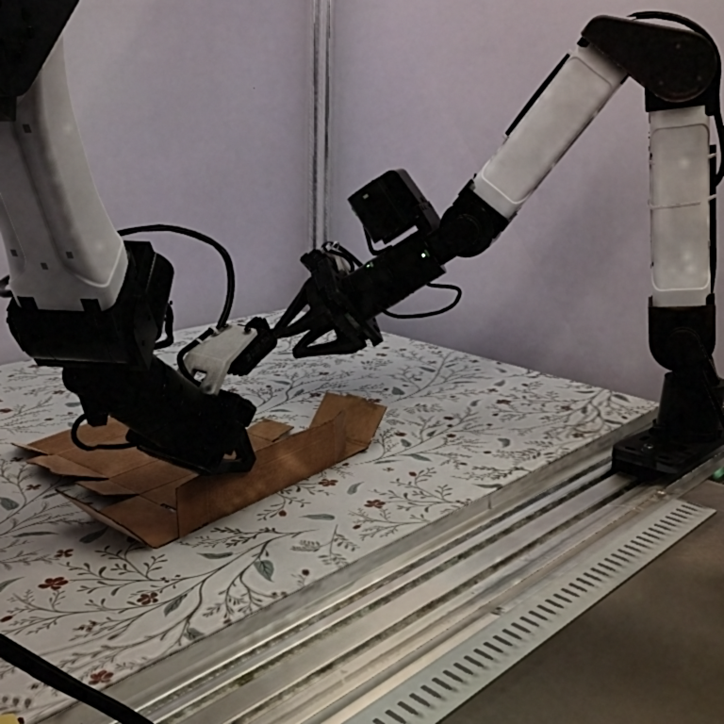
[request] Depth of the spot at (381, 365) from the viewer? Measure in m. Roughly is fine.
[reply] ~1.23 metres
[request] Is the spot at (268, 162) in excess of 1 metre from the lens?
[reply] Yep
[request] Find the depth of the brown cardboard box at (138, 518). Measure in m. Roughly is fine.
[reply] ~0.76 metres
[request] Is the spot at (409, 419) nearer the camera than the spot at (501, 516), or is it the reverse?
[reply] The spot at (501, 516)
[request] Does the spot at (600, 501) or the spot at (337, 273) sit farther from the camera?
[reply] The spot at (337, 273)
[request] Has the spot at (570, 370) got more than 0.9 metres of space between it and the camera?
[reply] Yep
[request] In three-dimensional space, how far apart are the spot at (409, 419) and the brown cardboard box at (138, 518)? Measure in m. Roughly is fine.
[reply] ~0.37 metres
